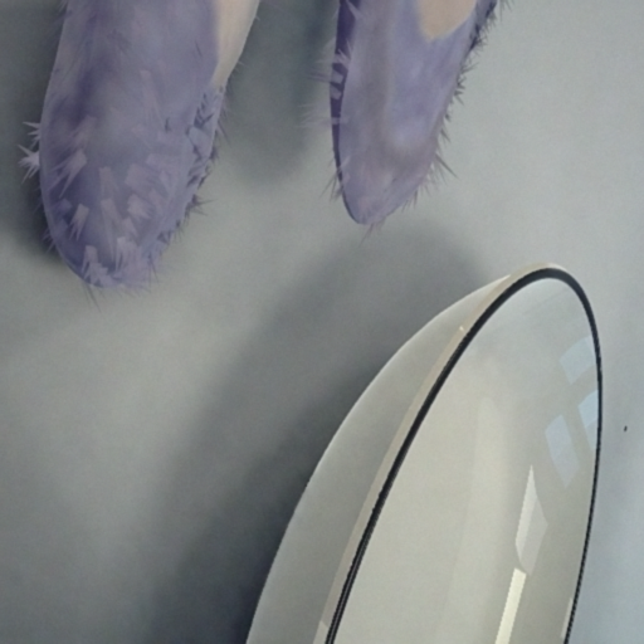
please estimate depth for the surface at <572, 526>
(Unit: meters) about 0.258 meters
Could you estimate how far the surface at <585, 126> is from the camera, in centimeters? about 29.5 centimeters
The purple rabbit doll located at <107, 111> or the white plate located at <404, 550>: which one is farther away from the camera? the white plate
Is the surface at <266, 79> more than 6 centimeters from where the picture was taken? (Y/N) Y
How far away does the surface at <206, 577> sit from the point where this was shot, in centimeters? about 13.9 centimeters
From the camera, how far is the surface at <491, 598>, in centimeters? about 24.9 centimeters
